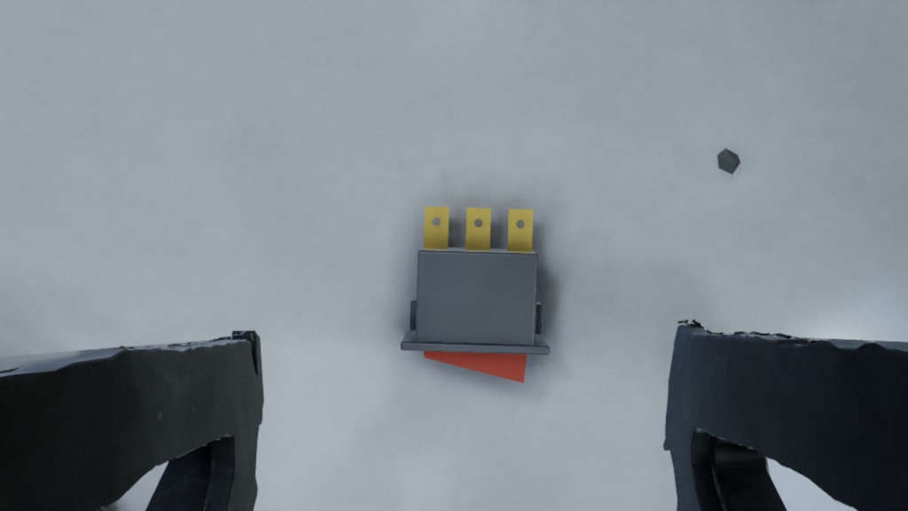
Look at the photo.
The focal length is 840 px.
Is pixel (x=443, y=223) beyond where the jaws end up after a 200 mm advance along their pointing direction? no
How far sideways must you move the gripper to be aligned with pixel (x=443, y=223)? 3 mm left
Please report the distance between the fingertips and pixel (x=461, y=311). approximately 60 mm
Give me the side offset to pixel (x=439, y=243), measured from the fingertips. 4 mm left
